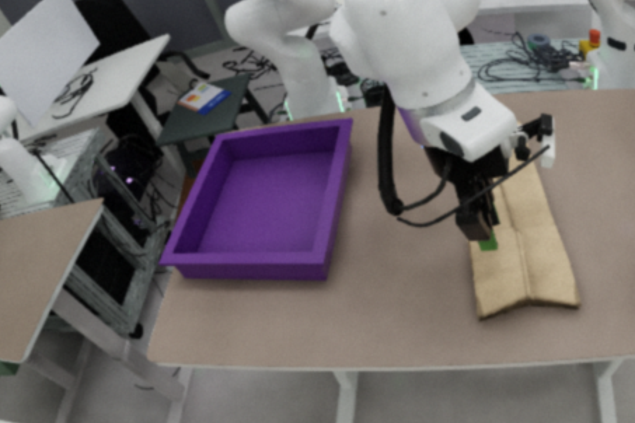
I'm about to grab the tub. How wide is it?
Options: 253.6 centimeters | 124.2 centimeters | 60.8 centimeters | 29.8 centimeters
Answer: 29.8 centimeters
